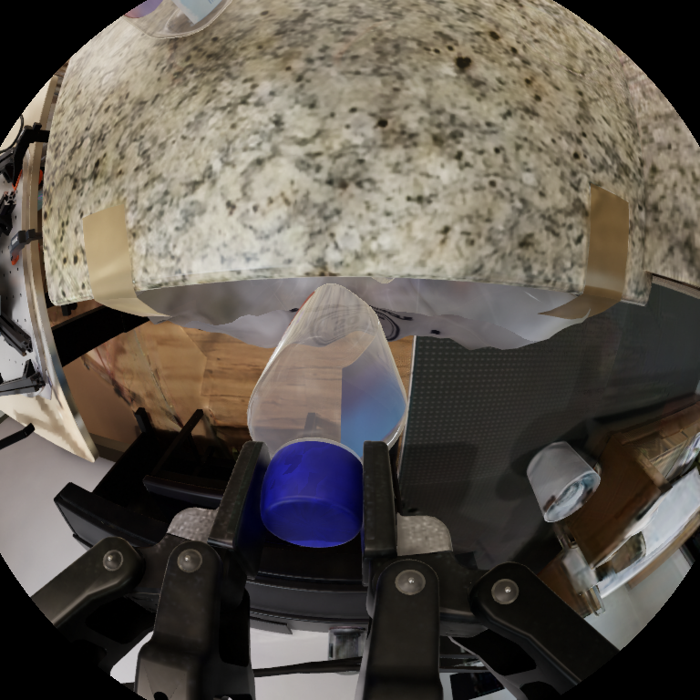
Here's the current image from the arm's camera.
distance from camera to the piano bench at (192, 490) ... 74.7 cm
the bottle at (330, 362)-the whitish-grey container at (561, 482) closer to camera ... The bottle
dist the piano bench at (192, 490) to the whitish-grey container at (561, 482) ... 164.1 cm
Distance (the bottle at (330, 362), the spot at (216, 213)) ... 10.1 cm
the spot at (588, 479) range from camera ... 108.5 cm
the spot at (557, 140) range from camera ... 9.7 cm
